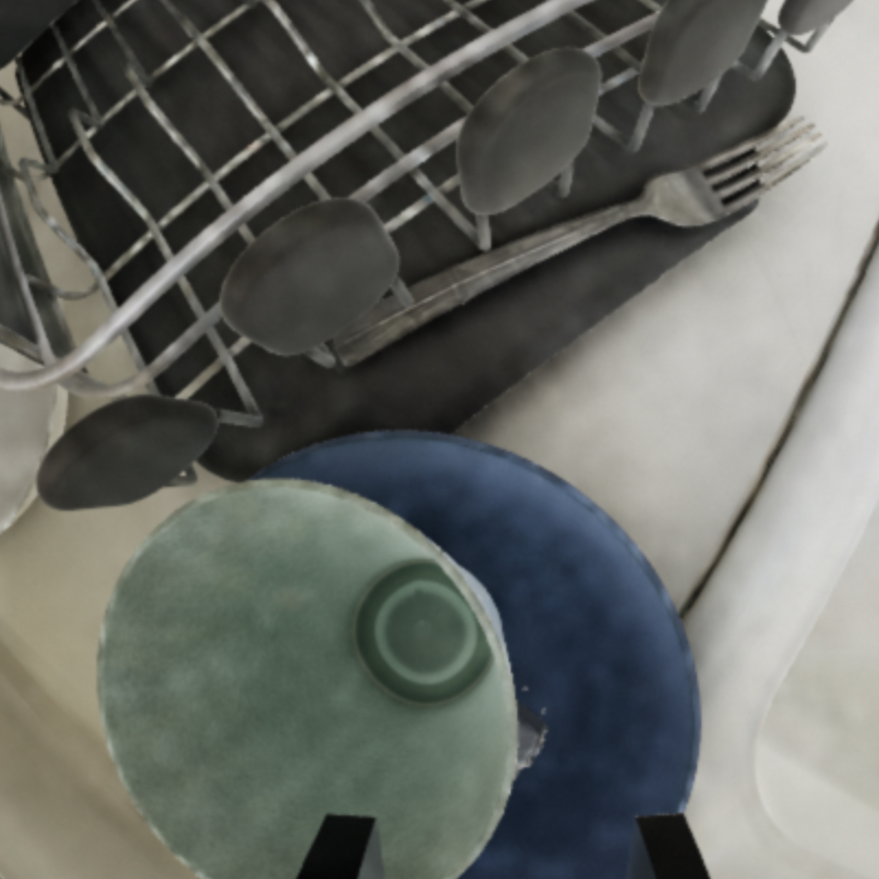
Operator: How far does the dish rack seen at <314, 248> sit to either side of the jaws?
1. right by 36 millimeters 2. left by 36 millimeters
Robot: 2
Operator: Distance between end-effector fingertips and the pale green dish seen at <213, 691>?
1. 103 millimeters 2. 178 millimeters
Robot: 1
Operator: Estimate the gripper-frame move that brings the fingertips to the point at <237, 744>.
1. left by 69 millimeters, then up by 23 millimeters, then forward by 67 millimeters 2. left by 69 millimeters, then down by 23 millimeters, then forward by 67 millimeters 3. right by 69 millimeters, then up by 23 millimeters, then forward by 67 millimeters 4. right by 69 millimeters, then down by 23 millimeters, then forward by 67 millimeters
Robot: 2
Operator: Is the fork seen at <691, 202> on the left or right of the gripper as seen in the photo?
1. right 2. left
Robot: 1
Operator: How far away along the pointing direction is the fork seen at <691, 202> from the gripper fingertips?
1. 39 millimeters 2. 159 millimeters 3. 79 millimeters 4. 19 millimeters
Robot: 2
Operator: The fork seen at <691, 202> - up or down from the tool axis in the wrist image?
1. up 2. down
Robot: 1
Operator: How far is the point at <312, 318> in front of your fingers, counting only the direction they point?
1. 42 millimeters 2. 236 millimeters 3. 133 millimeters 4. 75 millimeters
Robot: 4
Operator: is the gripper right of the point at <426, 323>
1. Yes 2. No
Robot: 1
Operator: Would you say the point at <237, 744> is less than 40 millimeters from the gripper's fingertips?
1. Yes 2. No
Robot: 2
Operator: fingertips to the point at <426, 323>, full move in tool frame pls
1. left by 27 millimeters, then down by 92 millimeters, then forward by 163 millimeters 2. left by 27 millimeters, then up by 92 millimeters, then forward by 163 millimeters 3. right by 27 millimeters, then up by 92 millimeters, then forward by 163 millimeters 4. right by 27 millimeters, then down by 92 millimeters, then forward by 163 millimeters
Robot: 2
